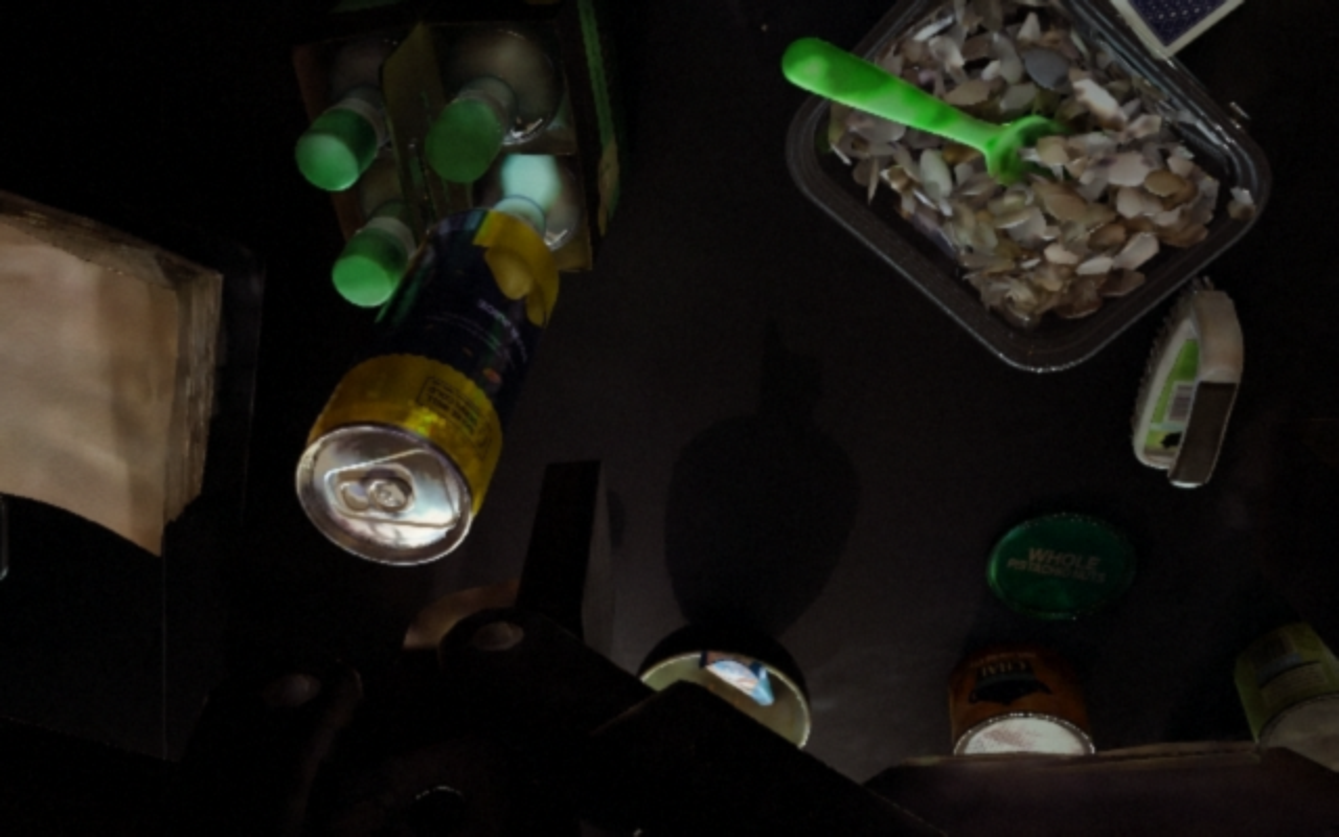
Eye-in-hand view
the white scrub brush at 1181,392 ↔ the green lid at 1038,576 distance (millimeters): 163
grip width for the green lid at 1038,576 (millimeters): 88
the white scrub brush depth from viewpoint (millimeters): 622
